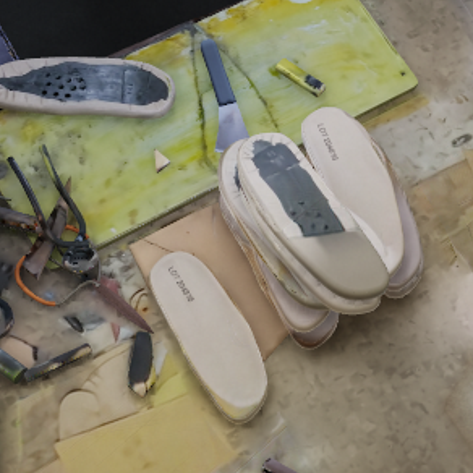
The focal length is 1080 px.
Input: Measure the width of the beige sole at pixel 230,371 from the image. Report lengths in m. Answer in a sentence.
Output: The beige sole at pixel 230,371 measures 0.09 meters across.
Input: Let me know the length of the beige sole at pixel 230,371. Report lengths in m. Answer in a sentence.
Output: The estimate for the length of the beige sole at pixel 230,371 is 0.25 meters.
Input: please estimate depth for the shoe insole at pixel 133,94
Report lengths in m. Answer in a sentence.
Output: The shoe insole at pixel 133,94 sits 1.54 meters from the camera.
